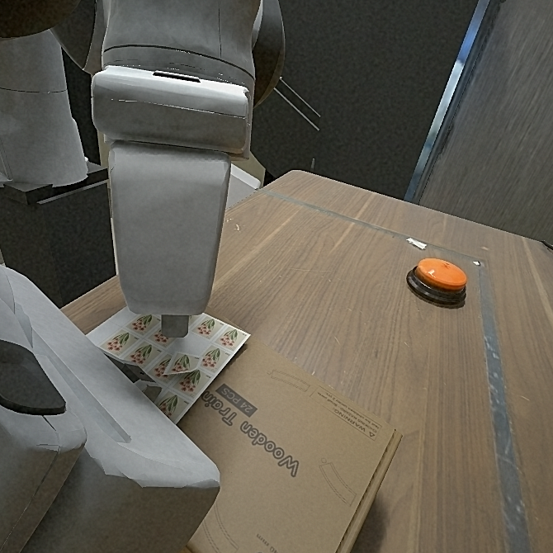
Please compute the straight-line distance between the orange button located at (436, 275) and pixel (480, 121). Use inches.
63.6 in

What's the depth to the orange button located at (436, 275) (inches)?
20.6 in

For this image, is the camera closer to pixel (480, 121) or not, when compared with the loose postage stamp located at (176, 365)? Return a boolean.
false

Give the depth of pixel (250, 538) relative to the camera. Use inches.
7.2 in

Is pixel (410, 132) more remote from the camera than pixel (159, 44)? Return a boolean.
true

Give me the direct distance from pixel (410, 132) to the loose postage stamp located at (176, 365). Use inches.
75.3 in

